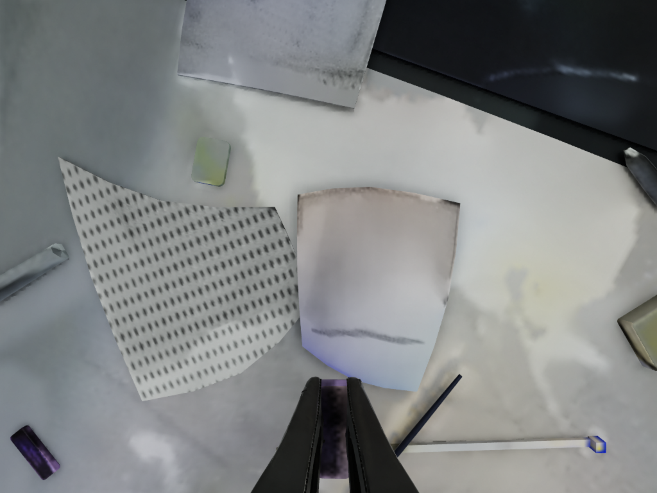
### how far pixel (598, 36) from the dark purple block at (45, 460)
0.457 m

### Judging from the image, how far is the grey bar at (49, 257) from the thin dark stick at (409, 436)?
0.263 m

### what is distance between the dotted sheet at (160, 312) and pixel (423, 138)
0.210 m

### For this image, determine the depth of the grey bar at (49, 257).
0.156 m

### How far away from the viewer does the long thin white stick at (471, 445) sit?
0.155 m

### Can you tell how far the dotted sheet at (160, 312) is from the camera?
0.160 m

